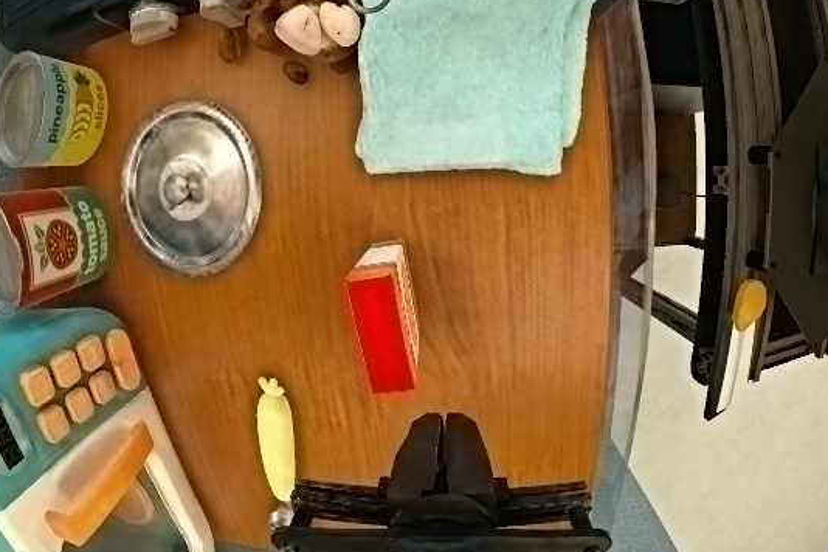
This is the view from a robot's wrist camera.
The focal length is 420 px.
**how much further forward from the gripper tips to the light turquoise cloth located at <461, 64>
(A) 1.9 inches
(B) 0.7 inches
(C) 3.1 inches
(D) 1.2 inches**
(A)

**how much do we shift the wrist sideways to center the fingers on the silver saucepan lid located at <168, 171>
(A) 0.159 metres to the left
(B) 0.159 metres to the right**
(A)

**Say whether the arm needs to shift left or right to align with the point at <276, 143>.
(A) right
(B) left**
(B)

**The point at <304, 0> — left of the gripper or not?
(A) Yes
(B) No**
(A)

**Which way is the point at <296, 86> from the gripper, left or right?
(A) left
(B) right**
(A)

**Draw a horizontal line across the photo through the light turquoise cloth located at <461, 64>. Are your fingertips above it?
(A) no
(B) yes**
(A)

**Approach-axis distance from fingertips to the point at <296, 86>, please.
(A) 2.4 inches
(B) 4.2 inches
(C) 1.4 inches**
(A)

